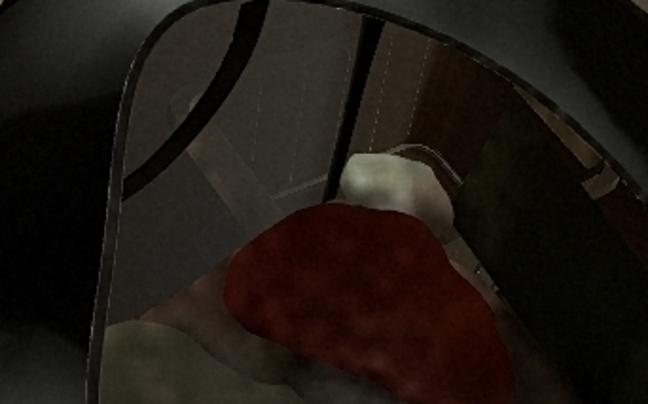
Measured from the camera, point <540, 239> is 26 inches away.
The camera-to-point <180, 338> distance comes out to 24 inches.
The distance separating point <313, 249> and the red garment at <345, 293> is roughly 1 inch.
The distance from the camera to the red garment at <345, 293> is 23 inches.
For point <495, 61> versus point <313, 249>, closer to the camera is point <495, 61>.
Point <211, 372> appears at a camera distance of 23 inches.
